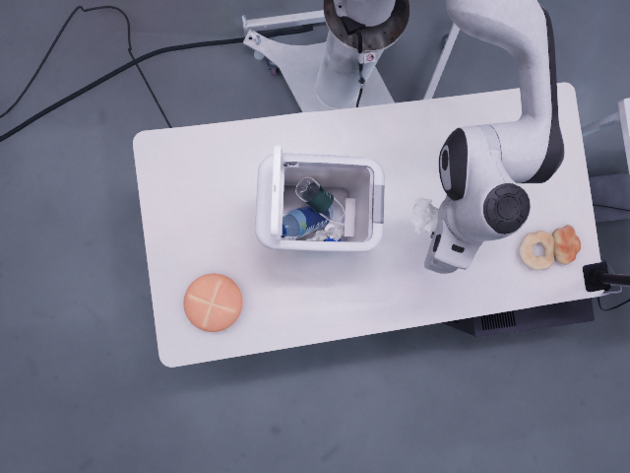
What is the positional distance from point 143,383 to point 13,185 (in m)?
0.94

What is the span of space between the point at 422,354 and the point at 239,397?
77.7cm

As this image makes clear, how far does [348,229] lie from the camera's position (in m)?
1.25

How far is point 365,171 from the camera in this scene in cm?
107.7

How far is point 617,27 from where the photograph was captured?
2219mm

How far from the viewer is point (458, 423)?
6.898ft

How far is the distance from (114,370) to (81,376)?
132mm

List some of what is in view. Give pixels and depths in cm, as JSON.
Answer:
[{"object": "white crumpled tissue", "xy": [416, 210], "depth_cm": 98.5}, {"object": "orange brown bread", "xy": [567, 255], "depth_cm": 134.4}, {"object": "ring bread", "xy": [525, 248], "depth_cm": 135.0}]

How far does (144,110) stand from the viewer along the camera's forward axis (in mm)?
2051

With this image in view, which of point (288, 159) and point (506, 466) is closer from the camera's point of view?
point (288, 159)

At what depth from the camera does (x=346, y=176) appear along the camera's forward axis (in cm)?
117.4

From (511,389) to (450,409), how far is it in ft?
0.91

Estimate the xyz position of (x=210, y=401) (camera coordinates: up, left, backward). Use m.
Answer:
(-0.667, 0.424, -2.029)

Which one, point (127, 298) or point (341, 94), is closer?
point (341, 94)

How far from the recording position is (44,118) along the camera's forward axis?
2020 mm

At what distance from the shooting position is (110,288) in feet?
6.61

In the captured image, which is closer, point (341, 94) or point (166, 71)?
point (341, 94)

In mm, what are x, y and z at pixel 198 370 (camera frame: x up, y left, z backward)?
(-540, 472, -2030)
